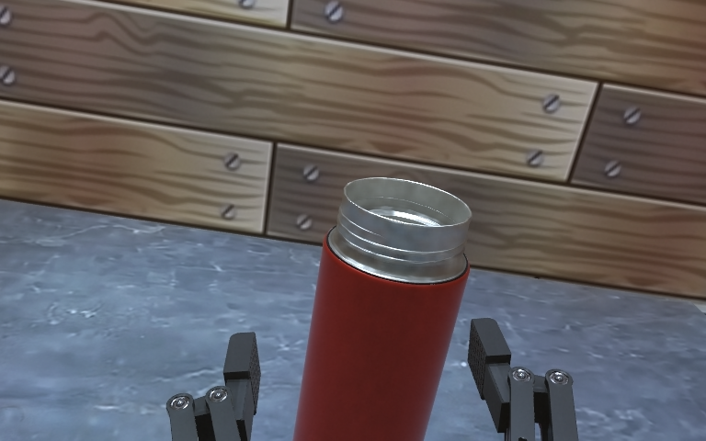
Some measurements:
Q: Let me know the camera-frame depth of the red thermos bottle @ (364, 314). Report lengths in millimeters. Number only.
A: 224
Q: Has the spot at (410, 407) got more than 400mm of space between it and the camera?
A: No.
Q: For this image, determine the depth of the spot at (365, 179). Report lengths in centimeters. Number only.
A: 25.5
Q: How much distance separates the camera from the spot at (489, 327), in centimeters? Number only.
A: 17.6
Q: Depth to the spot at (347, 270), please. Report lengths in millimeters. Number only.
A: 223
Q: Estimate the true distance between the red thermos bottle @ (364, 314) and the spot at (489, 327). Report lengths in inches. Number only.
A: 2.4
